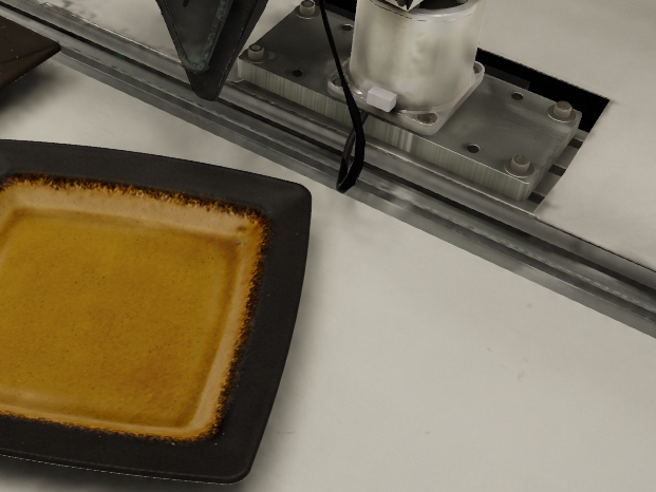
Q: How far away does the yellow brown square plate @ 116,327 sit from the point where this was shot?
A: 531 mm
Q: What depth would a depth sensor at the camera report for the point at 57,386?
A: 502 mm
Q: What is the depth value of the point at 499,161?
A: 624 mm
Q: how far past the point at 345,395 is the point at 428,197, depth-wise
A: 119 mm
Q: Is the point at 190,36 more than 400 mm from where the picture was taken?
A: yes
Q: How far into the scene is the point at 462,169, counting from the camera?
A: 631 mm
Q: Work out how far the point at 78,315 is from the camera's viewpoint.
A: 535 mm
